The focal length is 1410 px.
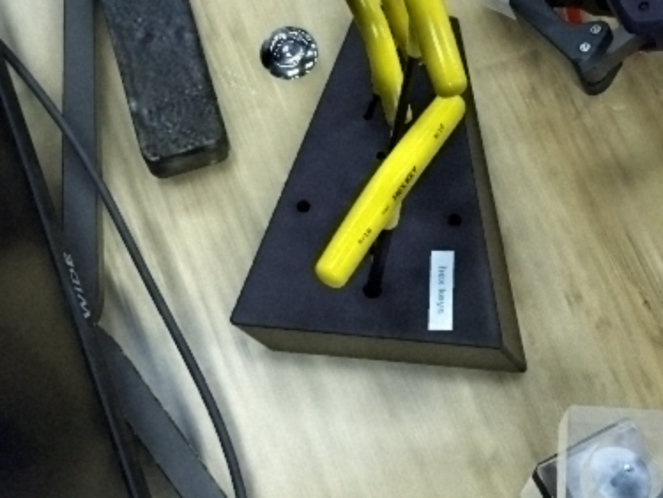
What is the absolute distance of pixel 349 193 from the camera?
0.710 meters

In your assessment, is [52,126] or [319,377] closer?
[319,377]

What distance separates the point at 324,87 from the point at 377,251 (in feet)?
0.490

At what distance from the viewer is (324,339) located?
68.9cm

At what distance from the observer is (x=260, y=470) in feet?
2.310

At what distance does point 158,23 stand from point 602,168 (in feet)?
0.807

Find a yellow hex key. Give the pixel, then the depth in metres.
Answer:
(359, 2), 0.638 metres

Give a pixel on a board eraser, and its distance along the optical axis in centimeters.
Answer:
[156, 16], 74.8 centimeters

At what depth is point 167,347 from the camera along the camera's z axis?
725mm

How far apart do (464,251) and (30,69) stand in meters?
0.265

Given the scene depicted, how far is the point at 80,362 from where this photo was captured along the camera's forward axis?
625 millimetres

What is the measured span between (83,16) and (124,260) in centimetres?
13.7

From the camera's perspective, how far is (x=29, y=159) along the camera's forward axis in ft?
2.201

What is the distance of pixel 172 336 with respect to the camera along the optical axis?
0.707 metres

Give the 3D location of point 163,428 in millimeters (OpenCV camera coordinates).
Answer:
(-83, 89, 694)

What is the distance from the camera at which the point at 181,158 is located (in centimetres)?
73.1

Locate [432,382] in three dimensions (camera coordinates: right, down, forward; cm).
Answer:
(5.1, 6.7, 71.3)
